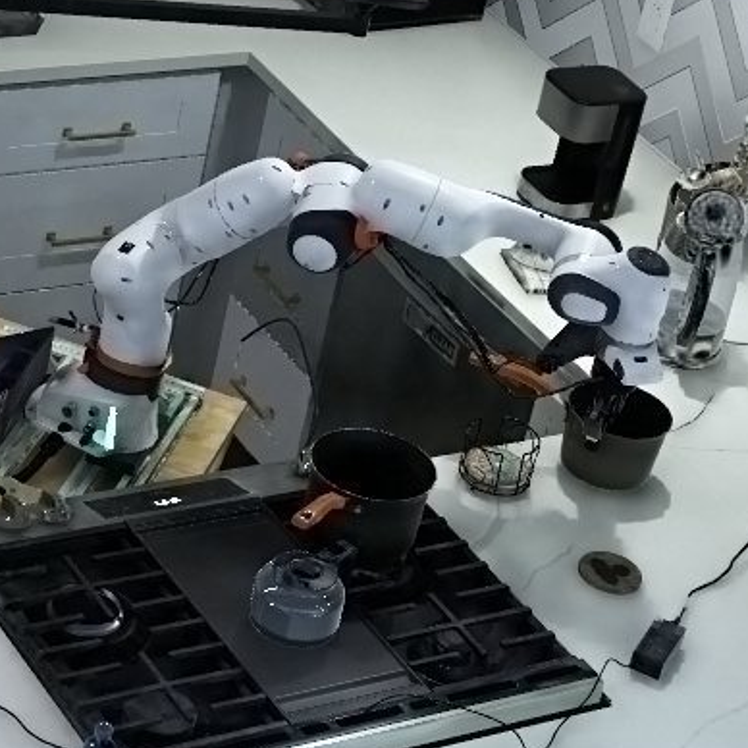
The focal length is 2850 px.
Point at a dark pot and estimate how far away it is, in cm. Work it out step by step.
Location: (347, 479)
Opposite edges: (308, 475), (421, 517)
Size in the image = √((421 − 308)² + (517 − 475)²) = 121 px
Actual size ≈ 17.6 cm
Depth = focal length × actual size / size in the image = 2850 × 17.6 / 121 = 414.5 cm
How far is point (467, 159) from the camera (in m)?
5.412
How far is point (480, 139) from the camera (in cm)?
549.0
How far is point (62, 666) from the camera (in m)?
3.956
